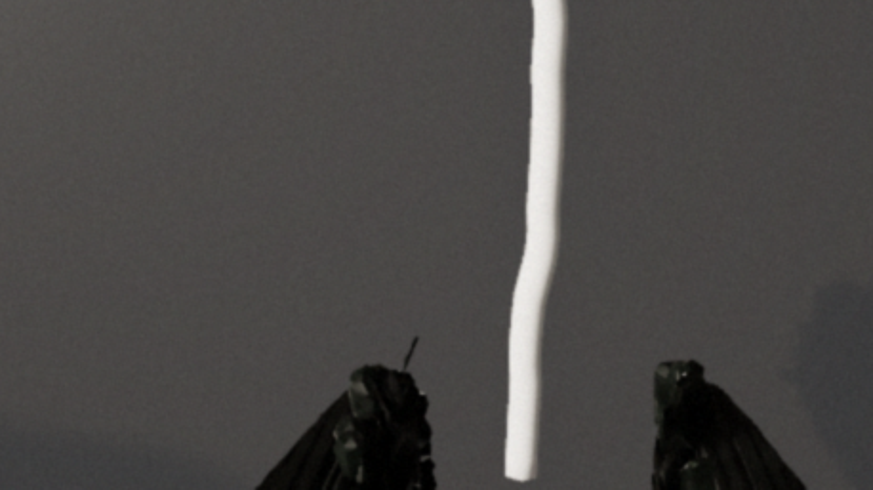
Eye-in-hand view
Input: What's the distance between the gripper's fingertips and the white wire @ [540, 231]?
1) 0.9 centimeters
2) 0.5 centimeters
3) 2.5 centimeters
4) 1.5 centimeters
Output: 3
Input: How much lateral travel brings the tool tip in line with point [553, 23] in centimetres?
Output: Right: 0.1 centimeters
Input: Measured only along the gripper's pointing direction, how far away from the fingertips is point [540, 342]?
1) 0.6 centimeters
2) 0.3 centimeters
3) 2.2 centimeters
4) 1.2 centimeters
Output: 3
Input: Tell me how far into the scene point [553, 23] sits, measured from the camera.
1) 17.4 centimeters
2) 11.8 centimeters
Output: 2
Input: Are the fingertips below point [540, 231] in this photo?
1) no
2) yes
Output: 2
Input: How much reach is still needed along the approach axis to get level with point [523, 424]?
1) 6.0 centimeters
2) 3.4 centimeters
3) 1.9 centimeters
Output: 3
